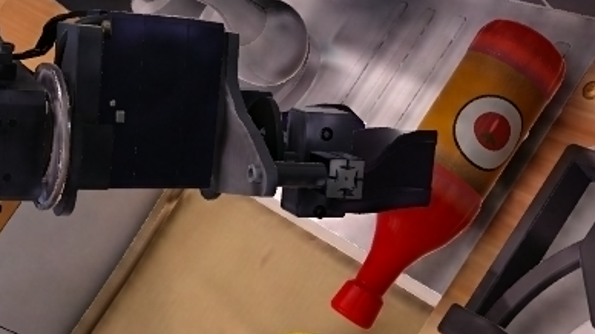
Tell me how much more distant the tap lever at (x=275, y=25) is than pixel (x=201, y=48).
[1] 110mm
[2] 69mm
1

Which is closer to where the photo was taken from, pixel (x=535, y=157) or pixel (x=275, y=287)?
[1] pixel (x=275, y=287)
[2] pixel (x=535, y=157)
2

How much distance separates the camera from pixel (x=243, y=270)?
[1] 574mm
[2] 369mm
1

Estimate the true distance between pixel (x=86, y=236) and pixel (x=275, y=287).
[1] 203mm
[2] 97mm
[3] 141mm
3

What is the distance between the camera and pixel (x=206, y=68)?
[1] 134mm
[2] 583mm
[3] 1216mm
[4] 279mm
4

